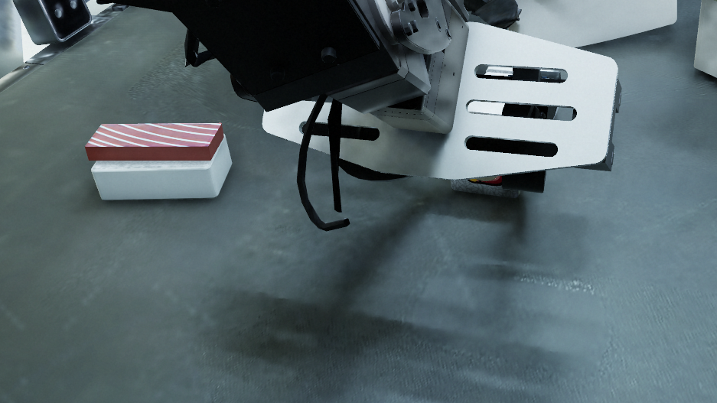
Input: Guess how far the white block at x=180, y=173 is from the lens. (Unit: inches) Number only.
Output: 19.5
Input: Looking at this photo, what's the depth of the spot at pixel x=193, y=313? (Unit: inches) Number only.
Output: 16.9
Input: Estimate the distance that separates the white block at x=180, y=173 and the spot at pixel x=187, y=238. (Unit: inches) Number only.
Output: 1.6
Input: Give an estimate of the distance between the spot at pixel x=262, y=298 and the spot at pixel x=428, y=369. (Unit: inches) Number only.
Output: 3.7
